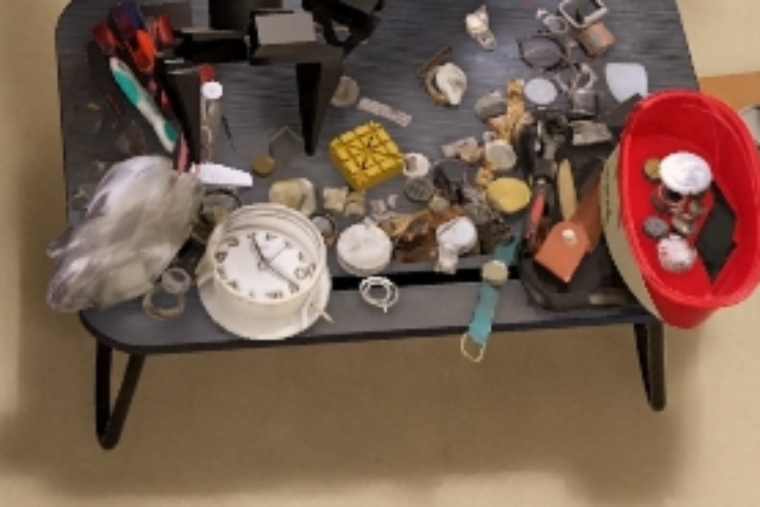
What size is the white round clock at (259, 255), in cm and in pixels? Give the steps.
True span ≈ 11.9 cm
Endpoints: (251, 206), (273, 339)
Span in the image = √((273 − 251)² + (339 − 206)²) = 135 px
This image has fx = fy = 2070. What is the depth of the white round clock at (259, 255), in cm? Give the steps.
Distance = focal length × true span ÷ span in the image = 2070 × 11.9 ÷ 135 = 182.5 cm
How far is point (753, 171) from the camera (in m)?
1.813
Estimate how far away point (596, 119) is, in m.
1.904
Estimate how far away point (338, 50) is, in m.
1.564
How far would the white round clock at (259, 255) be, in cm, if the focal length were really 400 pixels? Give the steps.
Distance = focal length × true span ÷ span in the image = 400 × 11.9 ÷ 135 = 35.3 cm
